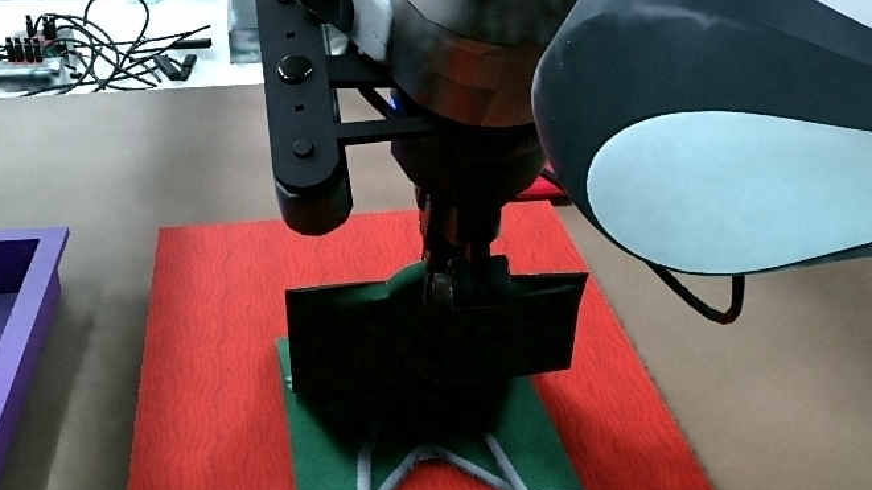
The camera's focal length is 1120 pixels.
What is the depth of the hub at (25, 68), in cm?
154.8
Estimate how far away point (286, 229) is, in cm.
100.4
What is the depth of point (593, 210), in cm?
31.6
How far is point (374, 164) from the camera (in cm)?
130.0
